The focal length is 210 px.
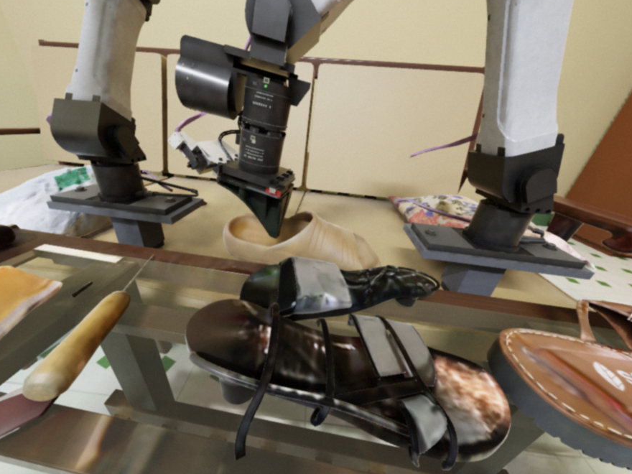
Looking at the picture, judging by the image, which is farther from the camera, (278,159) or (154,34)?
(154,34)

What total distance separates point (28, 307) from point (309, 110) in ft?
2.743

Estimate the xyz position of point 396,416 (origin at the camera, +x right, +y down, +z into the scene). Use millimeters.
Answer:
(46, 106, 138)

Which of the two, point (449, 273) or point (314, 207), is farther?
point (314, 207)

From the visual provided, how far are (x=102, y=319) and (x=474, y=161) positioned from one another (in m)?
0.454

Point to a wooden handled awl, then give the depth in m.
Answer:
(75, 356), 0.135 m

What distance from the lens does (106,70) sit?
270 mm

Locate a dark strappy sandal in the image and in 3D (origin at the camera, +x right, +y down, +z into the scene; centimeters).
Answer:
(339, 381), at (1.3, 8.8, 13.9)

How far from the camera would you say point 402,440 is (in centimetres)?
13.4

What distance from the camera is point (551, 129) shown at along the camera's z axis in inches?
9.86

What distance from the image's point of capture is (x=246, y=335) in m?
0.132

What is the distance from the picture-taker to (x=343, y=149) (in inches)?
31.64

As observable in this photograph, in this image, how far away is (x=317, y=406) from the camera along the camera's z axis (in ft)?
0.406

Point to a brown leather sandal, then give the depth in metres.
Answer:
(537, 375), 0.168 metres

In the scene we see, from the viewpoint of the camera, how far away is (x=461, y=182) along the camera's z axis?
0.897 metres

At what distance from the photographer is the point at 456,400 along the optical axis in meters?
0.157

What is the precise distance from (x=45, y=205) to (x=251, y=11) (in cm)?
50.8

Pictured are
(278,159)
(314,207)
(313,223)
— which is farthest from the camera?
(314,207)

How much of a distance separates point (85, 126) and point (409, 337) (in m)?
0.455

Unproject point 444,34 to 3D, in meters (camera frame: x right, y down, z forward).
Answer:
(0.740, -1.188, 1.223)
